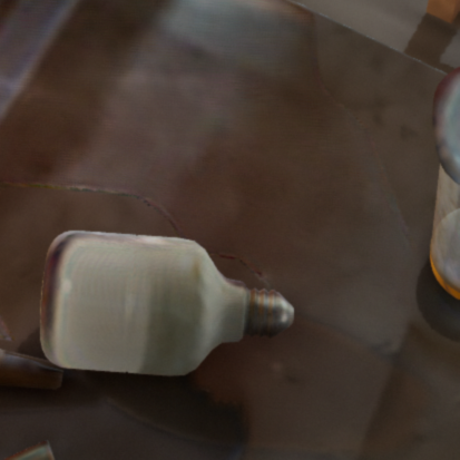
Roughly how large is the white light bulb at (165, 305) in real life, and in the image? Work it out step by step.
True size ≈ 13.5 cm
Opposite edges: (41, 297), (293, 315)
Apparent size = sqrt((293 - 41)^2 + (315 - 297)^2) = 253 px
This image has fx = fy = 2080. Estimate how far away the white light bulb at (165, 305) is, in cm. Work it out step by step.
Depth = focal length * true size / apparent size = 2080 * 13.5 / 253 = 111.0 cm
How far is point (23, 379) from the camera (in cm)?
112.1
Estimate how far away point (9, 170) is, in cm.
120.5
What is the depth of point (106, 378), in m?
1.14
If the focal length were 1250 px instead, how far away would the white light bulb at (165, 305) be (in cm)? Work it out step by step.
Depth = focal length * true size / apparent size = 1250 * 13.5 / 253 = 66.7 cm
